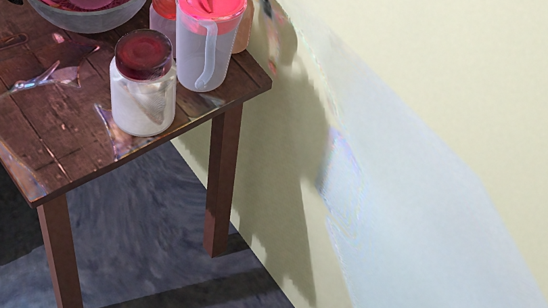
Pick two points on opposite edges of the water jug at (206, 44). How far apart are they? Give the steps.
Real size ≈ 11.9 cm
Endpoints: (176, 36), (232, 52)
Apparent size = √((232 − 176)² + (52 − 36)²) = 58 px
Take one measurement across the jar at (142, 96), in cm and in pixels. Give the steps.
Real size ≈ 12.3 cm
Endpoints: (111, 95), (175, 98)
Apparent size = √((175 − 111)² + (98 − 95)²) = 64 px
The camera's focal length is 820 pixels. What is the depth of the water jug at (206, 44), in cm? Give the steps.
Distance from the camera = focal length × real size / apparent size = 820 × 11.9 / 58 = 168.2 cm
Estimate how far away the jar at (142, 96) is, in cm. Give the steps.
Distance from the camera = focal length × real size / apparent size = 820 × 12.3 / 64 = 157.6 cm
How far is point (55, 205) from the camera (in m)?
1.69
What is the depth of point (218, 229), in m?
2.24
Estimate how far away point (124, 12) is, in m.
1.70
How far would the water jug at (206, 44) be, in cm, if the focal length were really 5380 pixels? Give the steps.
Distance from the camera = focal length × real size / apparent size = 5380 × 11.9 / 58 = 1103.8 cm
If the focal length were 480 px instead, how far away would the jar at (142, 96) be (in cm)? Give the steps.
Distance from the camera = focal length × real size / apparent size = 480 × 12.3 / 64 = 92.2 cm
